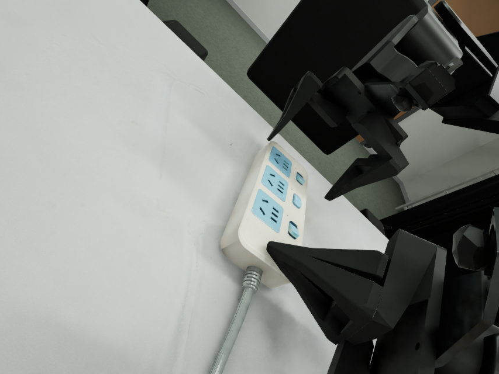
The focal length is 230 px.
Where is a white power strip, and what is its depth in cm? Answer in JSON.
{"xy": [262, 211], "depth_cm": 20.7}
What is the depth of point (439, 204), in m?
1.651
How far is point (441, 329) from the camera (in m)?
0.111
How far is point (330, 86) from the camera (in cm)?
27.0
